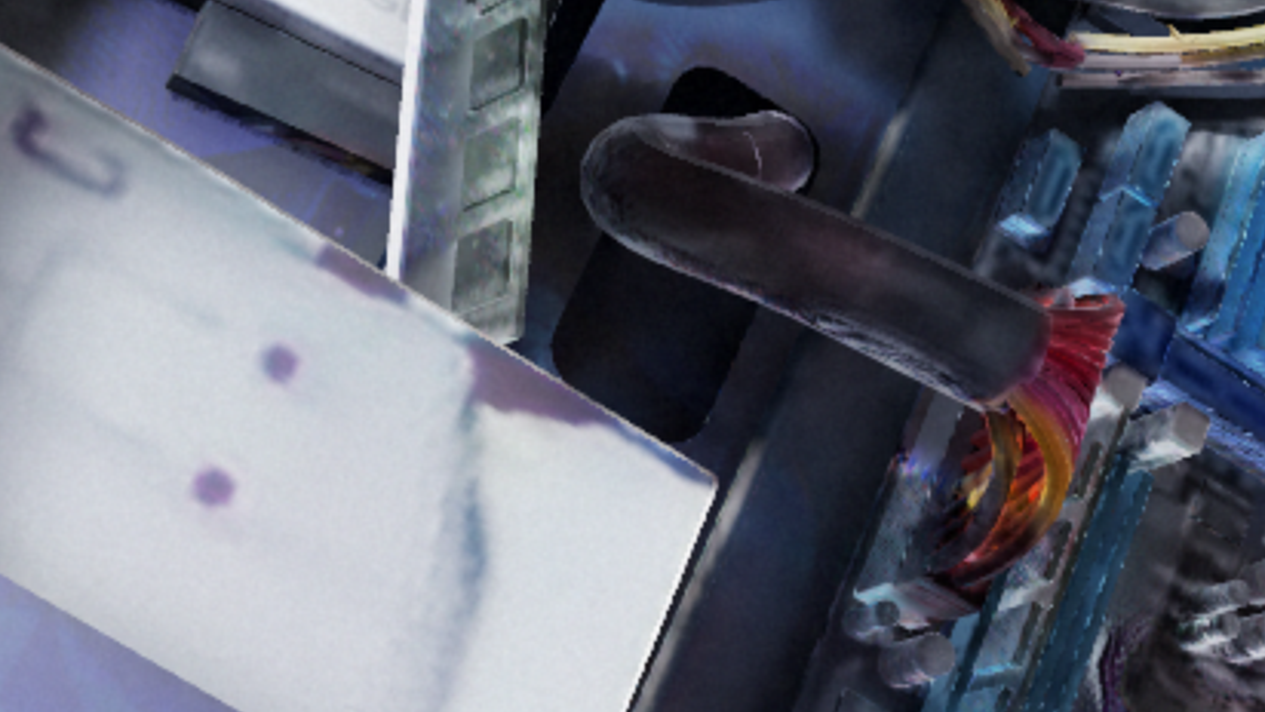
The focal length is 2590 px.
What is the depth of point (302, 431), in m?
0.21
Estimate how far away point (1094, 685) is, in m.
0.40
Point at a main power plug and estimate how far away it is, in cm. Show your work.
Pixel: (1011, 464)
Opposite edges: (948, 619), (1075, 297)
Span in the image = √((1075 − 948)² + (619 − 297)²) = 346 px
Real span ≈ 5.0 cm
Distance from the camera = focal length × real span ÷ span in the image = 2590 × 5.0 ÷ 346 = 37.4 cm
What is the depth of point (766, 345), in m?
0.41
